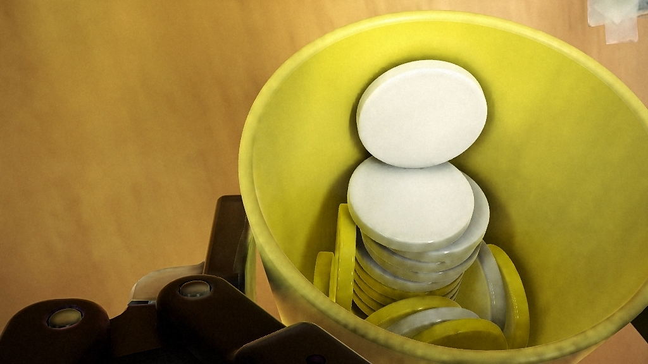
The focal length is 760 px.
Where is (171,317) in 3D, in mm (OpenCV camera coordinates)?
(-22, 20, 110)

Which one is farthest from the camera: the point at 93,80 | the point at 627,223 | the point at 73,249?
the point at 73,249

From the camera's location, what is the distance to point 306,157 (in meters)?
0.165

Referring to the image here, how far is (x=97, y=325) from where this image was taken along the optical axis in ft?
0.350

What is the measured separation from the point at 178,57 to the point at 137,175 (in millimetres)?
49

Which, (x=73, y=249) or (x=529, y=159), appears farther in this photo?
(x=73, y=249)

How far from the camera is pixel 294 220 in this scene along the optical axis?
17.1 cm

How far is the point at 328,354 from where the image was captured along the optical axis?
9.3cm

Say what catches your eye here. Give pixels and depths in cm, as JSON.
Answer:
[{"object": "white disc", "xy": [382, 192], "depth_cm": 17.1}, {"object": "yellow disc", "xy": [521, 332], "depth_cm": 17.6}]

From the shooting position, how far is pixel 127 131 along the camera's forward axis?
0.287 metres

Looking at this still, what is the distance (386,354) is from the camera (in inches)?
4.52

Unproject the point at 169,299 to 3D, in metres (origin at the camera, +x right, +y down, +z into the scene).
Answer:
(-0.023, 0.017, 0.113)

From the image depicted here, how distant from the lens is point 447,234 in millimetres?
164

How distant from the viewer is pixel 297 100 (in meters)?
0.151

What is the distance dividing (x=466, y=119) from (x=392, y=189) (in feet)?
0.074

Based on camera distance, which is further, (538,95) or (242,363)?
(538,95)

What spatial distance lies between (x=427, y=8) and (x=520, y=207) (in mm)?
123
